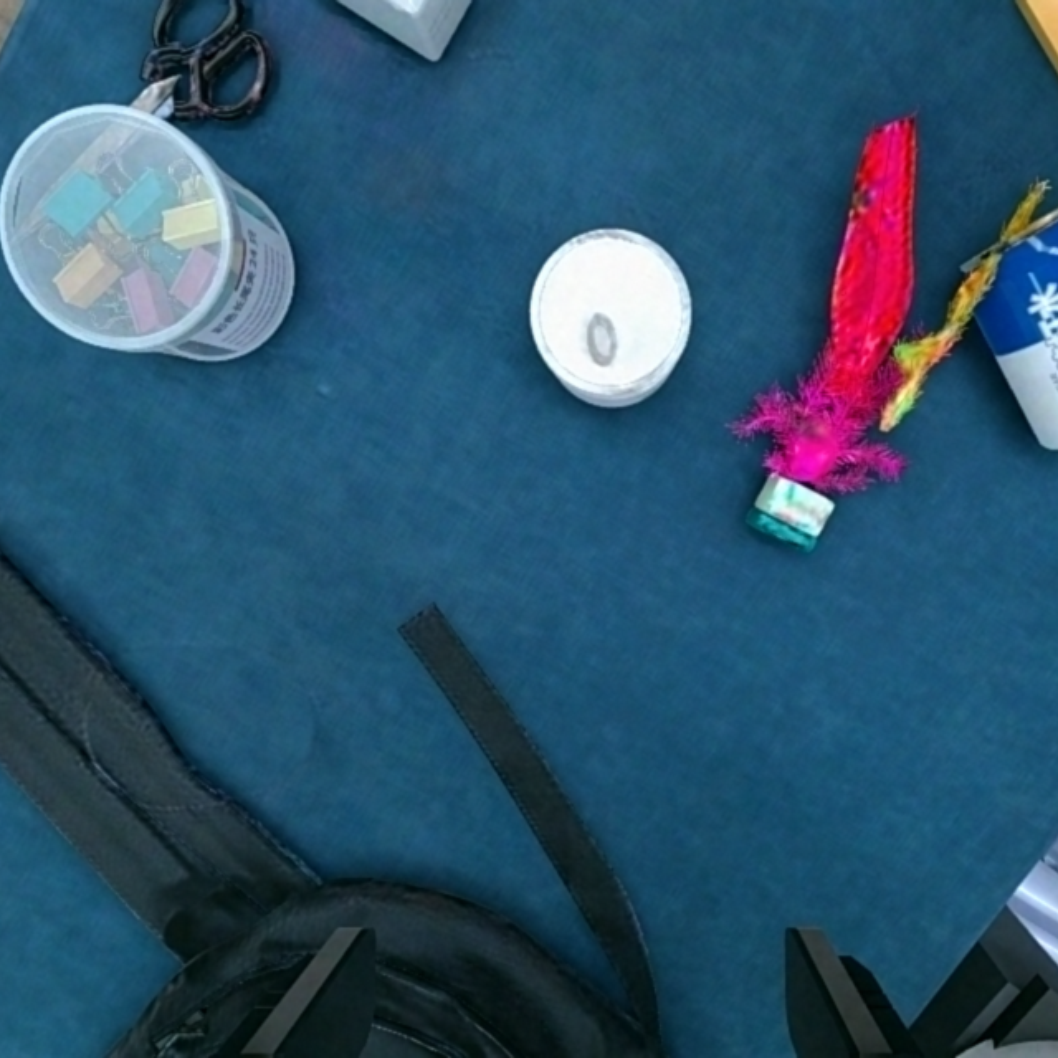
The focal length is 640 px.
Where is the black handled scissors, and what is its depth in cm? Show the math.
Location: (162, 108)
Opposite edges: (142, 61), (274, 61)
Size in pixels = 274 − 142 = 132 px
Physical size ≈ 6.5 cm
Depth = focal length × physical size ÷ size in pixels = 640 × 6.5 ÷ 132 = 31.5 cm
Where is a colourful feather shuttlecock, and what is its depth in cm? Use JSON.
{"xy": [886, 250], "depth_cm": 29.8}
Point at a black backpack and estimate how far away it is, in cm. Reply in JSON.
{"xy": [171, 858], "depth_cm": 36.5}
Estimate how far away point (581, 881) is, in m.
0.373
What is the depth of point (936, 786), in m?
0.369
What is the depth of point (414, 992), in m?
0.334
